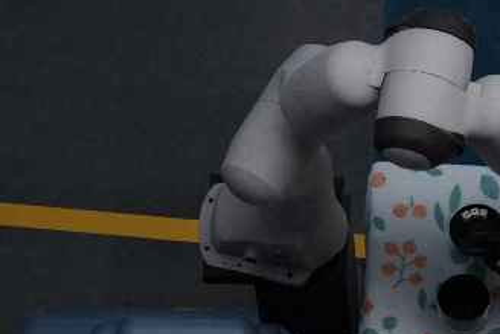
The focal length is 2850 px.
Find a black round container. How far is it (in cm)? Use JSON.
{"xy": [471, 308], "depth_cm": 423.6}
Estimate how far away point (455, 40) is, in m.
3.707
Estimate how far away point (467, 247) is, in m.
4.282
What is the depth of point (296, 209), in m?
4.096
